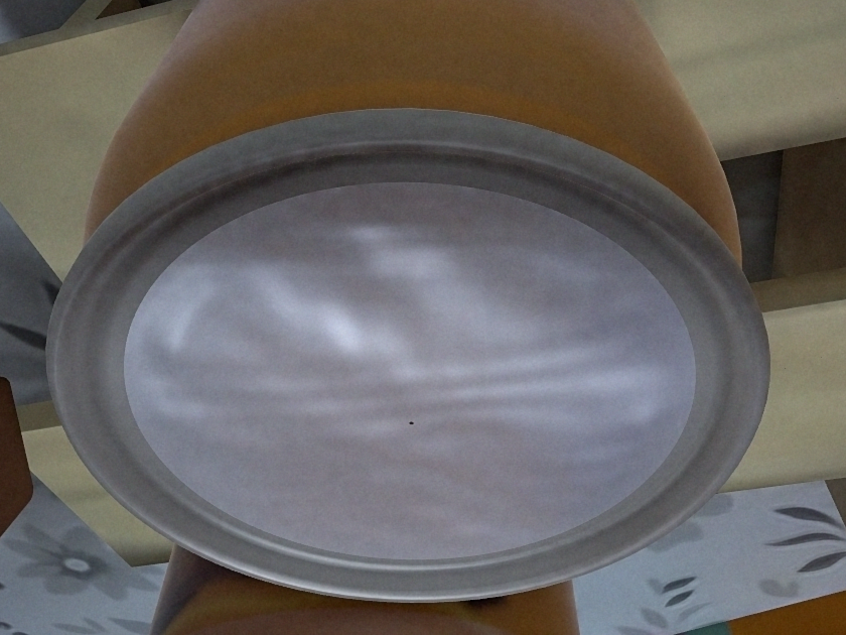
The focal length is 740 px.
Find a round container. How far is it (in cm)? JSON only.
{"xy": [574, 345], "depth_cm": 6.1}
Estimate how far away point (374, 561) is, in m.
0.085
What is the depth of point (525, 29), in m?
0.055
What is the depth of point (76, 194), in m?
0.151
